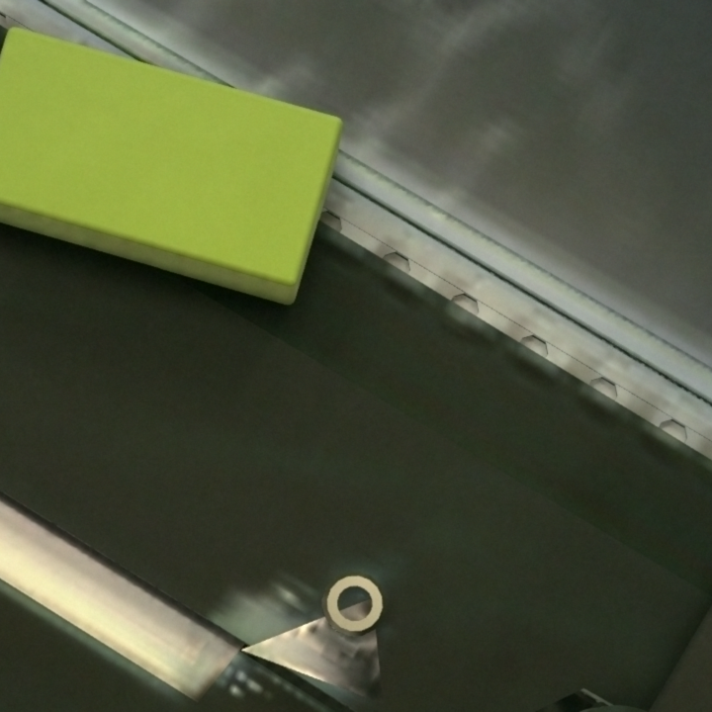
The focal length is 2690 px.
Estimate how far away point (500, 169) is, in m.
0.396
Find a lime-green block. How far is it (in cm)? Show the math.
Location: (223, 174)
Edge pixels: (124, 258), (177, 72)
Span in pixels = sqrt((177 - 124)^2 + (258 - 72)^2) = 193 px
Actual span: about 2.8 cm
Depth = focal length * actual span / span in pixels = 2690 * 2.8 / 193 = 39.0 cm
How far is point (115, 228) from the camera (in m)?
0.374
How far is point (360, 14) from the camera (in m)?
0.400
